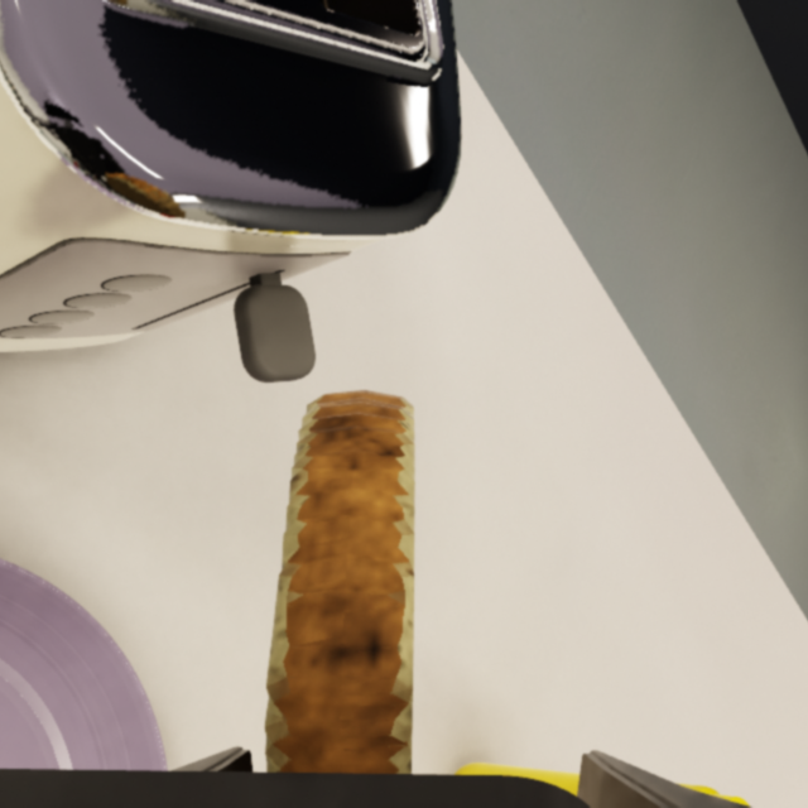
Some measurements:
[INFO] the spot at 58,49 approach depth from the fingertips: 97 millimeters
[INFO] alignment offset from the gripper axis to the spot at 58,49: left: 72 millimeters; up: 94 millimeters
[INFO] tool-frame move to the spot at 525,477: right: 53 millimeters; down: 193 millimeters; forward: 373 millimeters
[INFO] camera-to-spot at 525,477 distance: 576 millimeters
